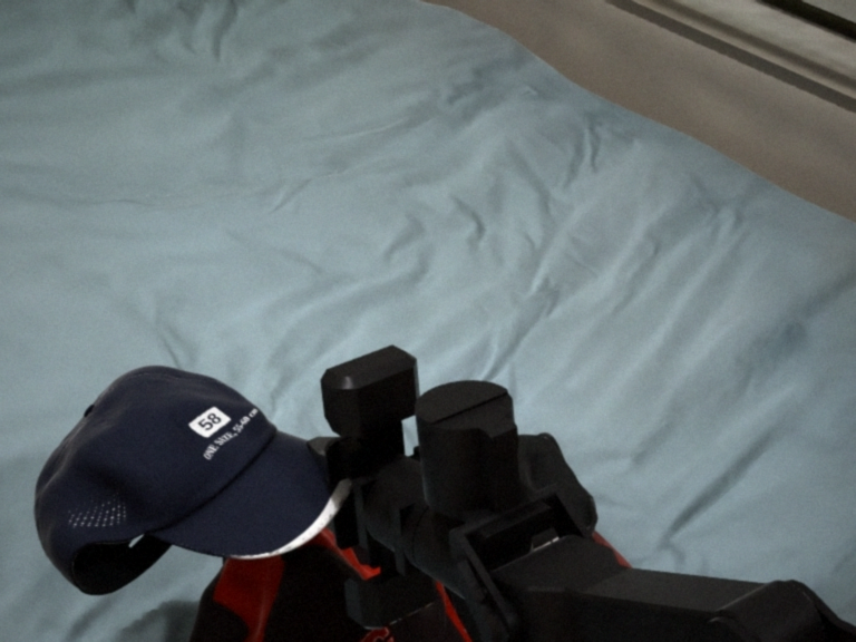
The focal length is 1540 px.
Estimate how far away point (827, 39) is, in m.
2.284
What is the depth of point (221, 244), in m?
1.671
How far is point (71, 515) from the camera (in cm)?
101.4
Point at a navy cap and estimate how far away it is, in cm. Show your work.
Location: (259, 478)
Edge pixels: (106, 593), (255, 405)
Span in pixels = √((255 − 106)² + (593 − 405)²) = 240 px
Physical span ≈ 16.3 cm
Depth = focal length × physical span / span in pixels = 1540 × 16.3 / 240 = 104.6 cm
